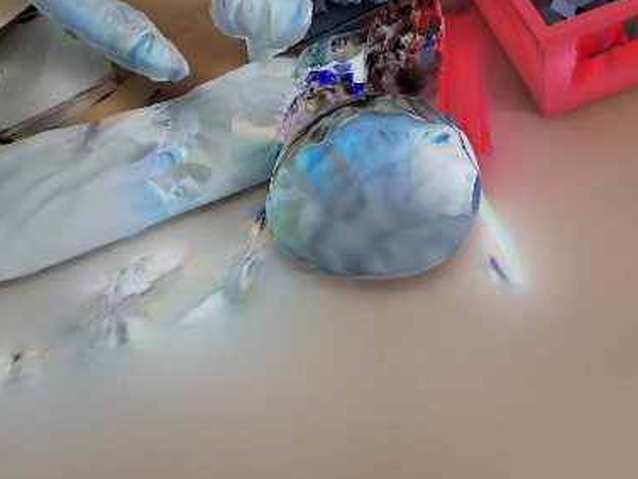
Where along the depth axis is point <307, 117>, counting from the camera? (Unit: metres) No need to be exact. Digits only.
0.90
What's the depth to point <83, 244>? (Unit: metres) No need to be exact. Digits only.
0.89
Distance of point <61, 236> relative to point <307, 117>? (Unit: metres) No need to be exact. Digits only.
0.30
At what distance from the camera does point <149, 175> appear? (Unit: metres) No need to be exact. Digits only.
0.89
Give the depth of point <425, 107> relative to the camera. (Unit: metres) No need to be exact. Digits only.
0.86
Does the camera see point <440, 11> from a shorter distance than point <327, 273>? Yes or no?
no
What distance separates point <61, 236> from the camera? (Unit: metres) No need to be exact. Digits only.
0.88
